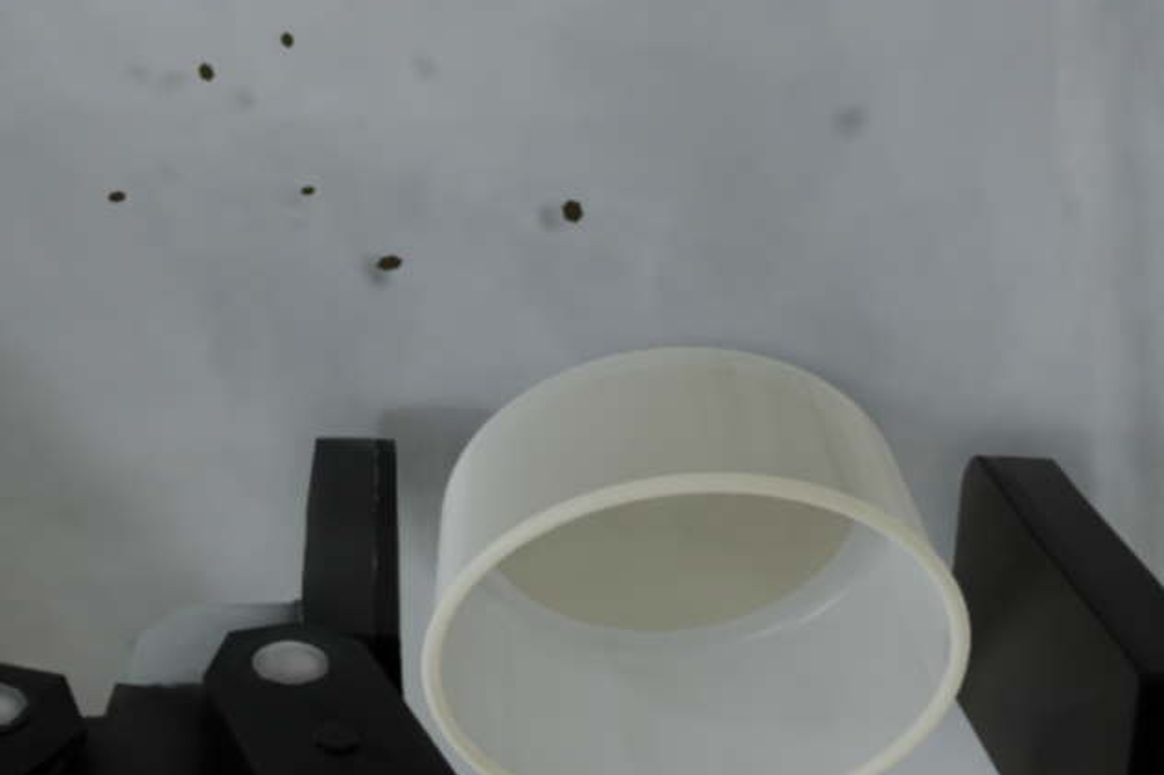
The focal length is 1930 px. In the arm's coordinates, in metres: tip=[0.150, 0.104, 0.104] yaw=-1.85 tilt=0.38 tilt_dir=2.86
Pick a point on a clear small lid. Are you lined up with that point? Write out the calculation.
Clear small lid: pixel (728, 588)
Spot straight below the gripper: (657, 481)
Offset right in the image ≈ 0.008 m
Offset up in the image ≈ -0.014 m
Image right, in the arm's axes = (cos(yaw), sin(yaw)) = (cos(-1.85), sin(-1.85)) = (-0.276, -0.961)
Image up, in the arm's axes = (-sin(yaw), cos(yaw)) = (0.961, -0.276)
Move = offset right × image right + offset up × image up = 0.008 × (-0.276, -0.961) + (-0.014) × (0.961, -0.276) = (-0.016, -0.004) m
Target = tip + move = (0.150, 0.104) + (-0.016, -0.004) = (0.134, 0.100) m
Distance to move = √((-0.016)² + (-0.004)²) = 0.016 m
Lined up (within 0.02 m)? 0.016 < 0.02, so yes
